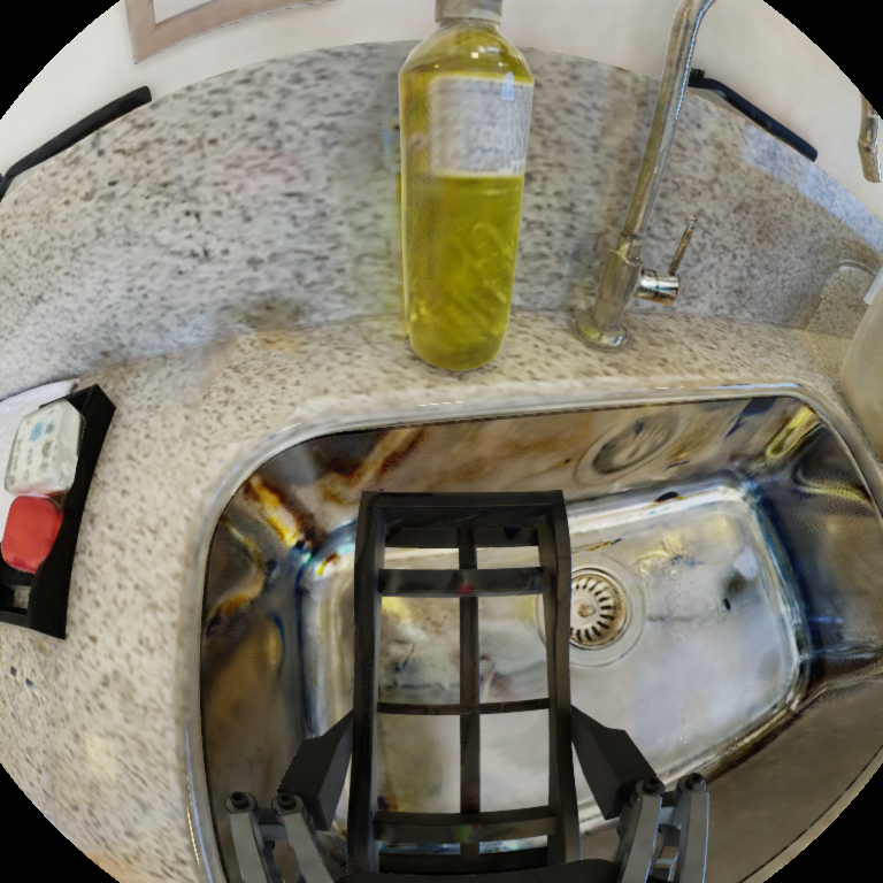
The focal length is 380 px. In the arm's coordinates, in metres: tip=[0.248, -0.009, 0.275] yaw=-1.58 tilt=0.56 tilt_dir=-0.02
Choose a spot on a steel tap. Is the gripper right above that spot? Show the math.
Steel tap: pixel (628, 266)
Spot straight below the gripper: (449, 688)
Gap right in the image ≈ 0.109 m
Gap up in the image ≈ 0.221 m
Image right, in the arm's axes = (cos(yaw), sin(yaw)) = (cos(-1.58), sin(-1.58)) = (-0.009, -1.000)
Image up, in the arm's axes = (-sin(yaw), cos(yaw)) = (1.000, -0.009)
Move = gap right · image right + gap up · image up = 0.109 · (-0.009, -1.000) + 0.221 · (1.000, -0.009) = (0.220, -0.111) m
Target = tip + move = (0.248, -0.009) + (0.220, -0.111) = (0.468, -0.120) m
Distance to move = √(0.220² + (-0.111)²) = 0.246 m
Lined up (within 0.02 m)? 0.246 ≥ 0.02, so no
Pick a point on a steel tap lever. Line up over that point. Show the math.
Steel tap lever: pixel (653, 279)
Spot straight below the gripper: (449, 688)
Gap right in the image ≈ 0.132 m
Gap up in the image ≈ 0.223 m
Image right, in the arm's axes = (cos(yaw), sin(yaw)) = (cos(-1.58), sin(-1.58)) = (-0.009, -1.000)
Image up, in the arm's axes = (-sin(yaw), cos(yaw)) = (1.000, -0.009)
Move = gap right · image right + gap up · image up = 0.132 · (-0.009, -1.000) + 0.223 · (1.000, -0.009) = (0.222, -0.134) m
Target = tip + move = (0.248, -0.009) + (0.222, -0.134) = (0.470, -0.143) m
Distance to move = √(0.222² + (-0.134)²) = 0.259 m
Lined up before the move (within 0.02 m)? 0.259 ≥ 0.02, so no
